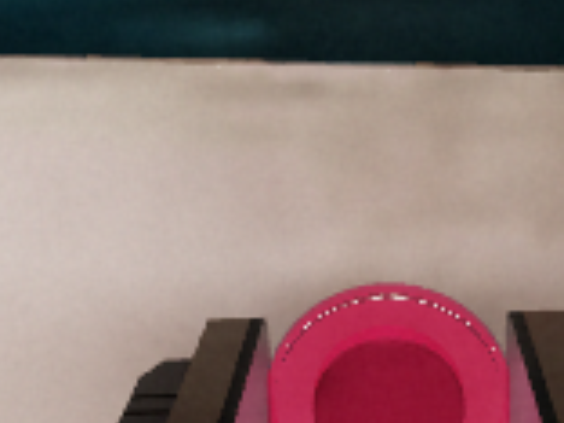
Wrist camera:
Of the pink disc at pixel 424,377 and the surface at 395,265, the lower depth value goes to the pink disc at pixel 424,377.
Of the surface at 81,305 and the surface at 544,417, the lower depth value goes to the surface at 544,417.
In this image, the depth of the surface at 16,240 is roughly 0.179 m.
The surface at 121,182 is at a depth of 0.176 m.
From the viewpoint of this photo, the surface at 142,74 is 0.172 m away.
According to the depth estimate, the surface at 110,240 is 0.178 m from the camera.
